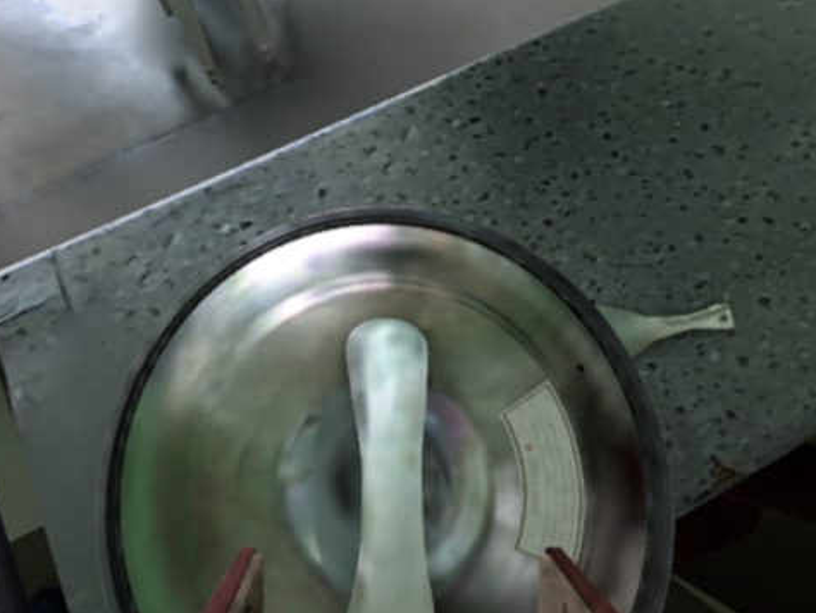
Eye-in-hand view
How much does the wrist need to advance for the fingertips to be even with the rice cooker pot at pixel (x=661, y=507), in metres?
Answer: about 0.117 metres
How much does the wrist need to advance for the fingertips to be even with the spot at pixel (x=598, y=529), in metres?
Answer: about 0.095 metres
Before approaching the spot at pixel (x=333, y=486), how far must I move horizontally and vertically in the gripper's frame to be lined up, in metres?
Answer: 0.023 metres to the left and 0.022 metres down
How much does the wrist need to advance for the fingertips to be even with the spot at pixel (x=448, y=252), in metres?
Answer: about 0.131 metres
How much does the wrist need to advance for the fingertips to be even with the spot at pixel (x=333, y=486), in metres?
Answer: about 0.099 metres
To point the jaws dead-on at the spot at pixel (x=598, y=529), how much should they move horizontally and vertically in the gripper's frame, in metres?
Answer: 0.102 metres to the right and 0.040 metres down
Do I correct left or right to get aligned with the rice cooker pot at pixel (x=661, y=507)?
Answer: right
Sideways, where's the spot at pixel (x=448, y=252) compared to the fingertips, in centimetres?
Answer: 3.9 centimetres to the right
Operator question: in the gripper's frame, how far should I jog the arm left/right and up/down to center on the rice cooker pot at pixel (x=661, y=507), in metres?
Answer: 0.149 metres to the right and 0.042 metres down
